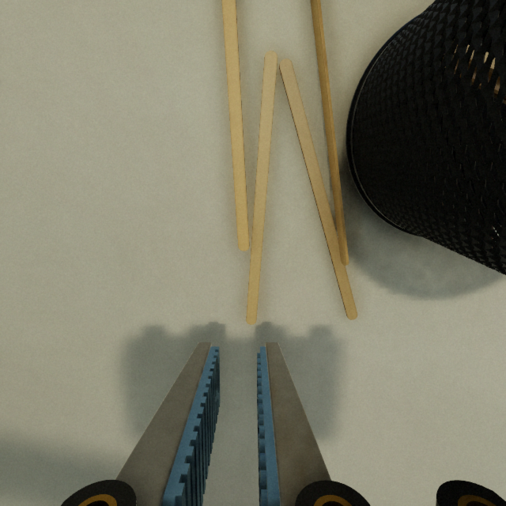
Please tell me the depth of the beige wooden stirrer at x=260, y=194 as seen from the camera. 12.3 cm
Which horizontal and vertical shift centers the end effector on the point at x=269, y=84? Right by 1.2 cm, up by 10.5 cm
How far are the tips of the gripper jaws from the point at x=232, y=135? 9.0 cm
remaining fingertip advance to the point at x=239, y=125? 1.9 cm
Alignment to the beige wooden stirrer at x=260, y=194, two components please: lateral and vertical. Right by 0.8 cm, up by 6.6 cm
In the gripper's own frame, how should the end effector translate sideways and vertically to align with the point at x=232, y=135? Left by 0.2 cm, up by 8.8 cm
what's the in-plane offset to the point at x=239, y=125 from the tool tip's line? Right by 0.0 cm, up by 9.1 cm
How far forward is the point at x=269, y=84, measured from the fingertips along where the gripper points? 1.7 cm
